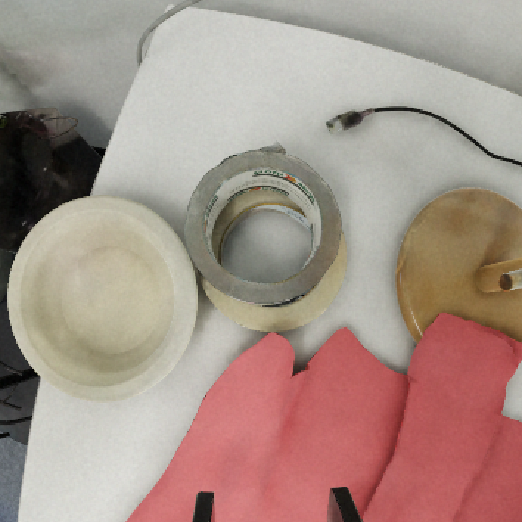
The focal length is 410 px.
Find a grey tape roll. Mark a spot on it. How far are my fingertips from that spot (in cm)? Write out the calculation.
Where the fingertips would meet: at (273, 507), depth ≈ 13.4 cm
Grey tape roll: at (235, 179), depth ≈ 27.6 cm
Ahead = object depth − fingertip depth = 27.6 − 13.4 = 14.2 cm
Right of the fingertips ≈ -1.8 cm
Down from the fingertips ≈ -14.1 cm
Total distance = √(ahead² + right² + down²) = √(14.2² + (-1.8)² + (-14.1)²) = 20.1 cm
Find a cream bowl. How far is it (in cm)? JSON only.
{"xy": [129, 276], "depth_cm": 32.9}
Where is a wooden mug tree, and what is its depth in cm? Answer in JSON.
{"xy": [484, 260], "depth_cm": 31.3}
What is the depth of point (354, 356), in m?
0.307
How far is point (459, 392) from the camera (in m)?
0.287
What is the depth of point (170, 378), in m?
0.311
